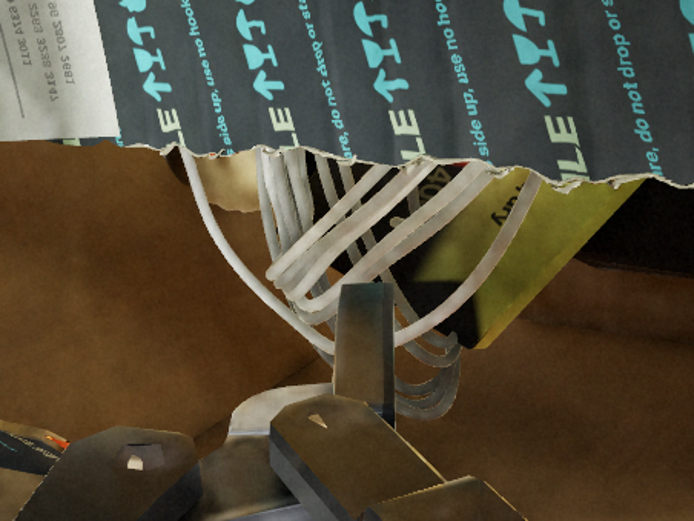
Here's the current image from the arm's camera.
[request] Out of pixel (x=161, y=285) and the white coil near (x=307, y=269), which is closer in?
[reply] the white coil near (x=307, y=269)
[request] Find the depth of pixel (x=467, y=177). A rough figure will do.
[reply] 25 cm
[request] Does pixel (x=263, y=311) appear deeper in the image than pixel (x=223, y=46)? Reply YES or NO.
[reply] YES
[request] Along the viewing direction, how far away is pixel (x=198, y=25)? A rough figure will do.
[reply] 23 cm
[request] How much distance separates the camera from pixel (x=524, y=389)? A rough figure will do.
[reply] 43 cm
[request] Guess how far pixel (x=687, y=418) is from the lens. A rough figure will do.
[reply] 39 cm
